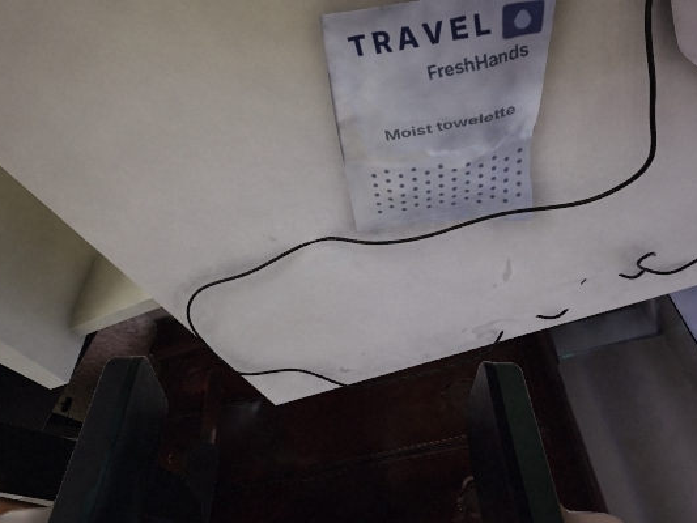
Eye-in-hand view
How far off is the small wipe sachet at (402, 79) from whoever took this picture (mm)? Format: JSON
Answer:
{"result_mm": 143}
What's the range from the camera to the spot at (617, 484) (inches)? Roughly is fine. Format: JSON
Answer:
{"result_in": 43}
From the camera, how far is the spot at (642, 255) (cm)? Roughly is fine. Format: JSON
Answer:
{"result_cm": 20}
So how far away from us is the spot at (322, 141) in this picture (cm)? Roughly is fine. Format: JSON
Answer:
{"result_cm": 16}
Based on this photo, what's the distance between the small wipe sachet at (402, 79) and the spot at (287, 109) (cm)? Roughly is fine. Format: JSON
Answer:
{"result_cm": 3}
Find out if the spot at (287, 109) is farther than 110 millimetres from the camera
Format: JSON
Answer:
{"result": true}
